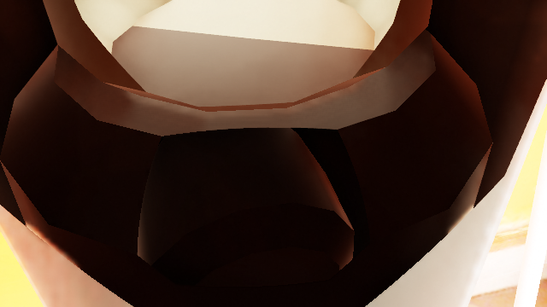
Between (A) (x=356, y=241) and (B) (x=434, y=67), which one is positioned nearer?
(B) (x=434, y=67)

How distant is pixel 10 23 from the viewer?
2.7cm

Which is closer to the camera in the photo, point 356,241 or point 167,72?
point 167,72

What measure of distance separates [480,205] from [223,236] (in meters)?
0.018

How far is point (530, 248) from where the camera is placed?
0.514 m

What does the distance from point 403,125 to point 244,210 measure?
0.051 ft

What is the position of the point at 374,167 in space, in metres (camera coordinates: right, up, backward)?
(0.004, 0.000, -0.018)

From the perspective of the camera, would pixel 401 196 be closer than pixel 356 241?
Yes

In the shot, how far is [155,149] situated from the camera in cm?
1.8

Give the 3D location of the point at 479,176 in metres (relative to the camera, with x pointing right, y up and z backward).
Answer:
(0.009, -0.001, -0.022)

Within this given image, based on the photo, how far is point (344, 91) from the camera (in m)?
0.020

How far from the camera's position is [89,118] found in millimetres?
19

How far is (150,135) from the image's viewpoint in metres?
0.018

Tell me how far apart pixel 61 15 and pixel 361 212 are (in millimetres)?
29

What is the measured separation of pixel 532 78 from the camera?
0.022 m

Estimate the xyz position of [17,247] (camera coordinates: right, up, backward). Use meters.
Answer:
(-0.009, -0.003, -0.017)

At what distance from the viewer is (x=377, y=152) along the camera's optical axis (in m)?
0.018

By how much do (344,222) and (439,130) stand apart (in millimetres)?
17

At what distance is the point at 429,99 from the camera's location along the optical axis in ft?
0.067

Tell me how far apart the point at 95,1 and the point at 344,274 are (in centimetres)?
1.7
